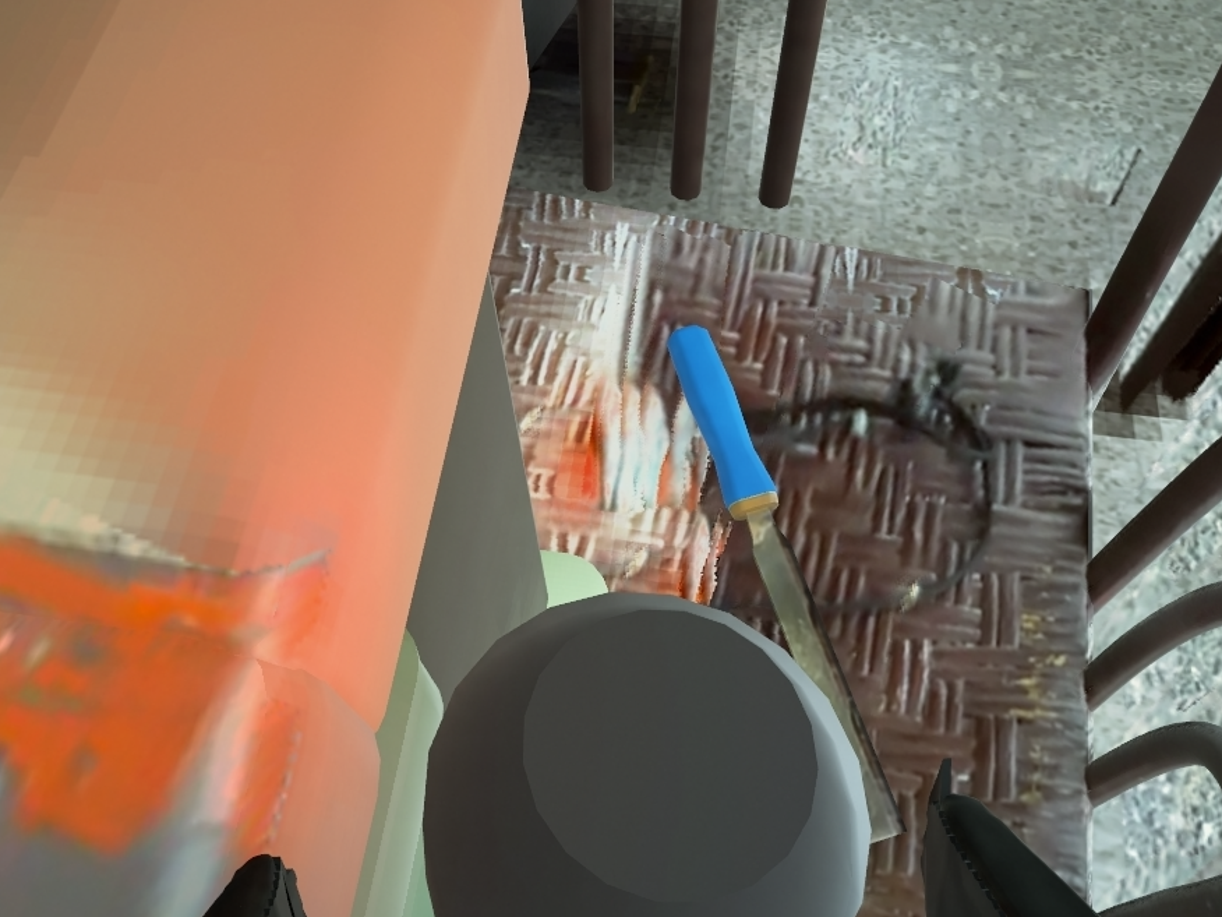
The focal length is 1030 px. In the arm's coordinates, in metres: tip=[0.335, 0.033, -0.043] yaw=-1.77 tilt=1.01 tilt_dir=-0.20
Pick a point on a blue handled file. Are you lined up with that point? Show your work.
Blue handled file: at (713, 397)
Spot straight below the gripper: (613, 884)
Offset right in the image ~ 0.058 m
Offset up in the image ~ 0.224 m
Image right, in the arm's axes = (cos(yaw), sin(yaw)) = (cos(-1.77), sin(-1.77)) = (-0.198, -0.980)
Image up, in the arm's axes = (-sin(yaw), cos(yaw)) = (0.980, -0.198)
Move = offset right * image right + offset up * image up = 0.058 * (-0.198, -0.980) + 0.224 * (0.980, -0.198) = (0.208, -0.101) m
Target = tip + move = (0.335, 0.033) + (0.208, -0.101) = (0.543, -0.068) m
Distance to move = sqrt(0.208**2 + (-0.101)**2) = 0.231 m
Lined up (within 0.02 m)? 0.231 >= 0.02, so no
